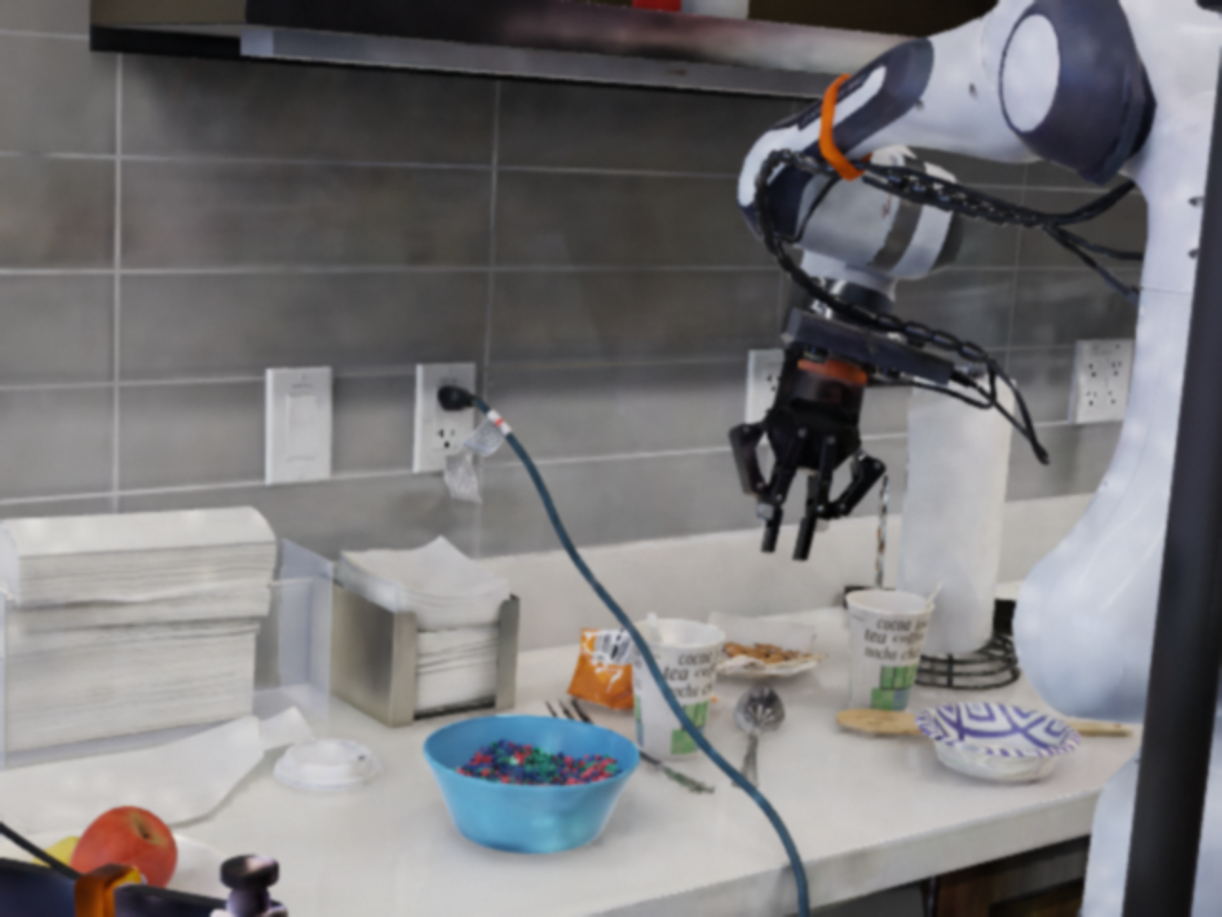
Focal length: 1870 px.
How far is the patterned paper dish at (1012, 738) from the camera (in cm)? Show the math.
Actual size ≈ 13.0 cm
Opposite edges: (924, 732), (1069, 750)
Size in pixels = √((1069 - 924)² + (750 - 732)²) = 146 px
Depth = focal length · actual size / size in pixels = 1870 · 13.0 / 146 = 166.5 cm
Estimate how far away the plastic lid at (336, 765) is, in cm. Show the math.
Actual size ≈ 9.0 cm
Opposite edges: (274, 765), (379, 765)
Size in pixels = 379 - 274 = 105 px
Depth = focal length · actual size / size in pixels = 1870 · 9.0 / 105 = 160.3 cm
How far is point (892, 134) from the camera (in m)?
1.339
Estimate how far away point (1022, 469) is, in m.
2.477
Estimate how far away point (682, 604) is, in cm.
214.6
